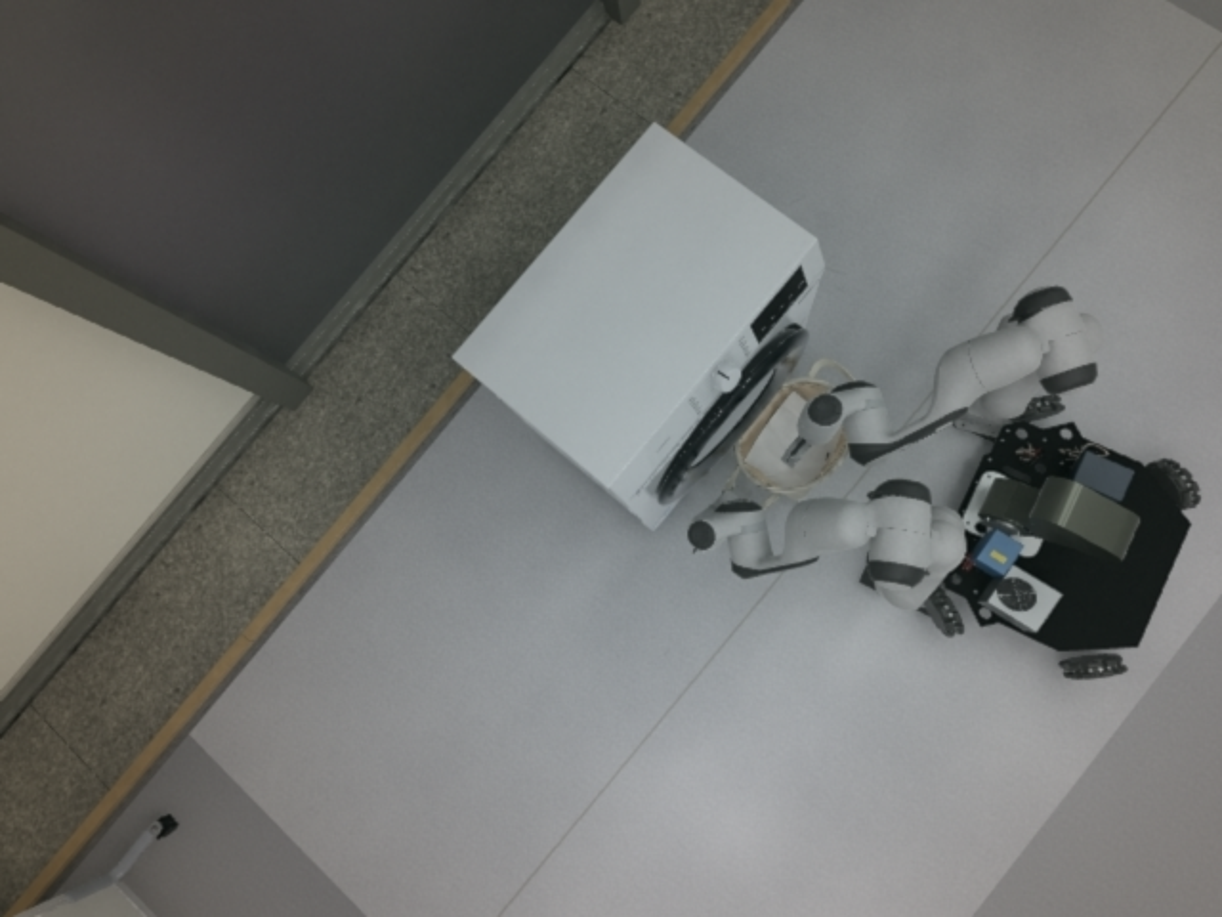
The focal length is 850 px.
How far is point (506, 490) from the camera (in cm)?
245.0
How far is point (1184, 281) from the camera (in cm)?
230.9
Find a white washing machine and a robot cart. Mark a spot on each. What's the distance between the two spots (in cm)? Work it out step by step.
White washing machine: at (674, 369), depth ~ 158.9 cm
Robot cart: at (1072, 551), depth ~ 212.1 cm
Gap in the image plane ~ 110.1 cm
Depth gap = 212.1 - 158.9 = 53.2 cm
Straight-line distance = sqrt(gap in the image plane**2 + depth gap**2) = sqrt(110.1**2 + 53.2**2) = 122.3 cm
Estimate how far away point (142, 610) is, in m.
2.416
